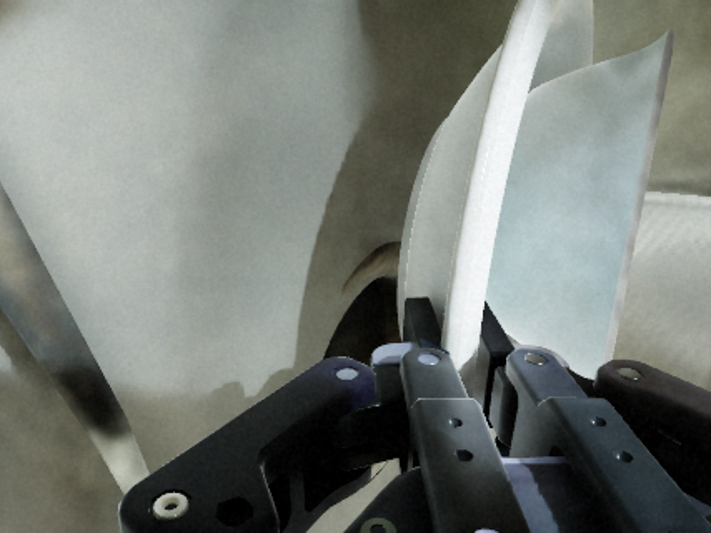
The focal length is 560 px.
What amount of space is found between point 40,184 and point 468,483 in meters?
0.094

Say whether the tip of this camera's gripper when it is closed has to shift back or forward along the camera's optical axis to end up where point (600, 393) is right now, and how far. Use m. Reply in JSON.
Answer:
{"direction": "back", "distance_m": 0.051}

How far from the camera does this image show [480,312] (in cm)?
14.0

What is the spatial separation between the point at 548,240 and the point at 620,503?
0.413ft

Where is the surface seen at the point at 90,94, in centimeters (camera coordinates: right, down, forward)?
(-5.3, -3.5, 11.2)

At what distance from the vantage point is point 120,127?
4.68 inches

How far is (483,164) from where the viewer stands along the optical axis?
0.131m

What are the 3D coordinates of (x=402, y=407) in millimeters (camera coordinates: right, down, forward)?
(10, 30, 121)

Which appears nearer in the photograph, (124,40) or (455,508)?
(455,508)

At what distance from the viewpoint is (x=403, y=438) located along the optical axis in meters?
0.124

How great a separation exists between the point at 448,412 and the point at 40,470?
0.288ft

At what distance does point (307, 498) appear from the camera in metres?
0.115

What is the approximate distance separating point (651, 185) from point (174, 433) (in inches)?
15.55

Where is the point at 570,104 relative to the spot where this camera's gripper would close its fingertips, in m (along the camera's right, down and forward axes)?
(0.050, -0.076, 0.029)

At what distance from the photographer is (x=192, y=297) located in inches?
5.76

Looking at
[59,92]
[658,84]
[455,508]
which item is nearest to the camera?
[455,508]

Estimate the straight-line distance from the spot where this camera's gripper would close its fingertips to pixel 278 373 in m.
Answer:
0.056

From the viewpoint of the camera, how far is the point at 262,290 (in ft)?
0.558

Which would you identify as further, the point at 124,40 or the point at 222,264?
the point at 222,264

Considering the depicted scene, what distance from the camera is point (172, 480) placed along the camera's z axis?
0.283 feet

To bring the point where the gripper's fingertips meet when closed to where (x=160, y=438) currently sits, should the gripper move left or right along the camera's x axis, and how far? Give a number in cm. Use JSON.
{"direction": "left", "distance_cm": 7.7}

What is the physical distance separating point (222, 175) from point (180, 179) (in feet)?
0.045

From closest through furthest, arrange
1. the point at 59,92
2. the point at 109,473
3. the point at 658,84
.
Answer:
the point at 59,92 → the point at 109,473 → the point at 658,84

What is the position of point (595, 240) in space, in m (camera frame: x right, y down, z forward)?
(0.077, -0.008, 0.183)

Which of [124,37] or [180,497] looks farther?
[124,37]

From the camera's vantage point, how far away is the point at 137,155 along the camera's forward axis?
12.4 centimetres
